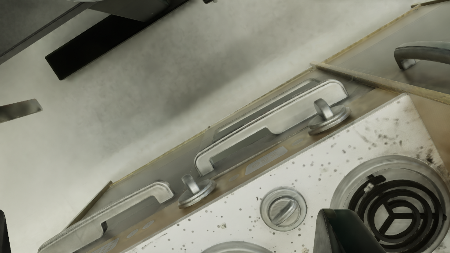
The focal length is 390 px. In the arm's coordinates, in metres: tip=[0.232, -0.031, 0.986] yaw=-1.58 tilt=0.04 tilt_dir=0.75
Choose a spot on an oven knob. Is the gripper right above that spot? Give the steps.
Oven knob: pixel (199, 188)
Where the gripper would land: (231, 58)
Error right in the image ≈ -0.033 m
Error up in the image ≈ -0.137 m
Image right, in the arm's axes = (cos(yaw), sin(yaw)) = (cos(-1.58), sin(-1.58)) = (-0.009, -1.000)
Image up, in the arm's axes = (-sin(yaw), cos(yaw)) = (1.000, -0.009)
Move = error right * image right + error up * image up = -0.033 * (-0.009, -1.000) + (-0.137) * (1.000, -0.009) = (-0.137, 0.034) m
Target = tip + move = (0.232, -0.031) + (-0.137, 0.034) = (0.095, 0.003) m
Length of the move = sqrt((-0.137)^2 + 0.034^2) = 0.141 m
Lined up (within 0.02 m)? 0.141 >= 0.02, so no
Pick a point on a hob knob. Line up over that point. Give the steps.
Hob knob: pixel (284, 207)
Where the gripper would land: (231, 58)
Error right in the image ≈ 0.066 m
Error up in the image ≈ -0.140 m
Image right, in the arm's axes = (cos(yaw), sin(yaw)) = (cos(-1.58), sin(-1.58)) = (-0.009, -1.000)
Image up, in the arm's axes = (-sin(yaw), cos(yaw)) = (1.000, -0.009)
Move = error right * image right + error up * image up = 0.066 * (-0.009, -1.000) + (-0.140) * (1.000, -0.009) = (-0.141, -0.065) m
Target = tip + move = (0.232, -0.031) + (-0.141, -0.065) = (0.091, -0.096) m
Length of the move = sqrt((-0.141)^2 + (-0.065)^2) = 0.155 m
Lined up already (within 0.02 m)? 0.155 >= 0.02, so no
